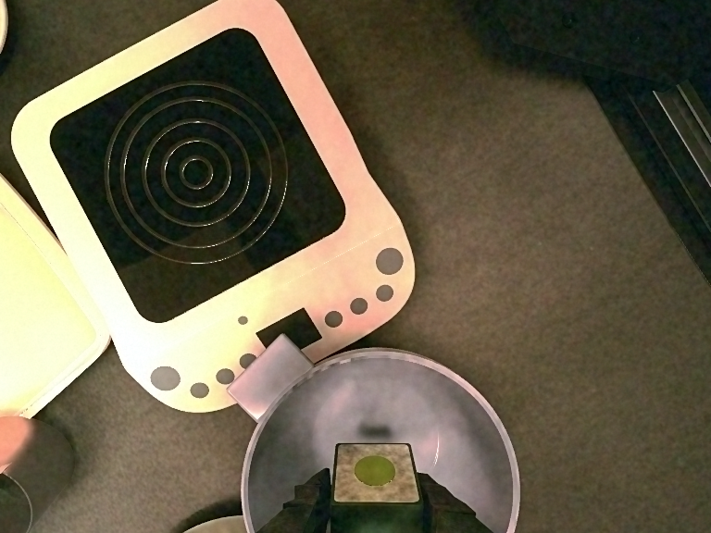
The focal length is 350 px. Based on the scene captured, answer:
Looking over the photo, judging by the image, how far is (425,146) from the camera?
20.3 centimetres

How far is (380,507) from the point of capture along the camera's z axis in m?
0.134

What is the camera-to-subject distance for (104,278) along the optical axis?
0.171 meters

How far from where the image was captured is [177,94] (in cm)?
17.0

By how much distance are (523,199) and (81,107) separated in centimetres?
23.6

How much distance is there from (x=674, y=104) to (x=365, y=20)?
17.3 centimetres

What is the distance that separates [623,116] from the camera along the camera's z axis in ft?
0.673

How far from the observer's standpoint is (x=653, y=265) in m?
0.201

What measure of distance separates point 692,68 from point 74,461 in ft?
1.290

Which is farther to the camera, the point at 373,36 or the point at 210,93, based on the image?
the point at 373,36

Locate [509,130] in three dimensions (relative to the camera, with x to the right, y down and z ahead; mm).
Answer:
(89, -79, 203)

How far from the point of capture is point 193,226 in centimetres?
16.9

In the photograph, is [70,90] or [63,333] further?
[63,333]

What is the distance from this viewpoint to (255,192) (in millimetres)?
169

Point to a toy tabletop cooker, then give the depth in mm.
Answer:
[253,246], 169 mm

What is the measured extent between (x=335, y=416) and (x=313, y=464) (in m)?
0.030

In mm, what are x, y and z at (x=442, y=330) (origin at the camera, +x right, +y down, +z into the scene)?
(50, 37, 203)
